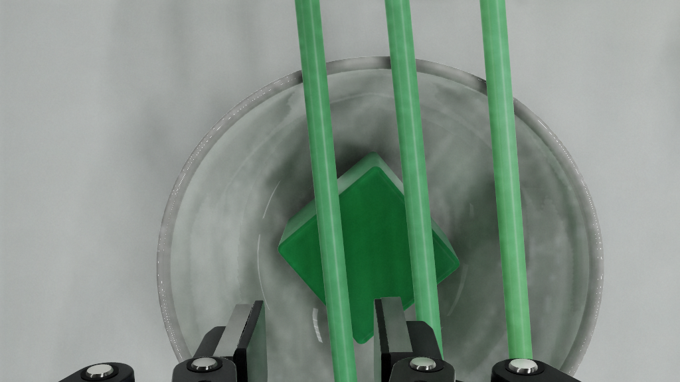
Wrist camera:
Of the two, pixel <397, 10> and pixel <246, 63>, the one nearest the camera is pixel <397, 10>.
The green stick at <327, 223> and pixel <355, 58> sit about 55 mm from each other.
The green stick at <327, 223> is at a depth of 263 mm.
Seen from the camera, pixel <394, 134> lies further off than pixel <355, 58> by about 71 mm.
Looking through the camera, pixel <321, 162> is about 260 mm away.
